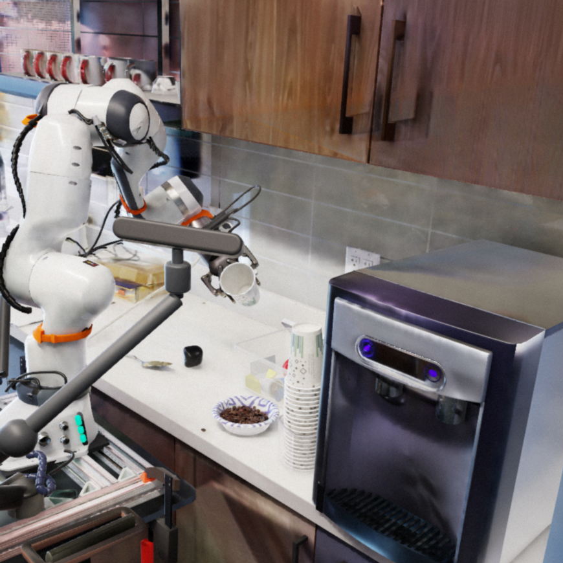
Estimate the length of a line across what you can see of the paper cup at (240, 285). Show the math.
Actual span: about 8.0 cm
Edge pixels: (231, 296), (254, 272)
Apparent span = sqrt((254 - 231)^2 + (296 - 272)^2) = 33 px
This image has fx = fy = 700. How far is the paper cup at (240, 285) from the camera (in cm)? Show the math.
Distance = focal length * actual span / apparent span = 700 * 8.0 / 33 = 169.7 cm
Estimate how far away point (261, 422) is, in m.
1.581
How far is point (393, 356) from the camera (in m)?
1.092
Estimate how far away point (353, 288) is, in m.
1.149
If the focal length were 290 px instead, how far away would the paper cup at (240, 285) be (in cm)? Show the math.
Distance = focal length * actual span / apparent span = 290 * 8.0 / 33 = 70.3 cm
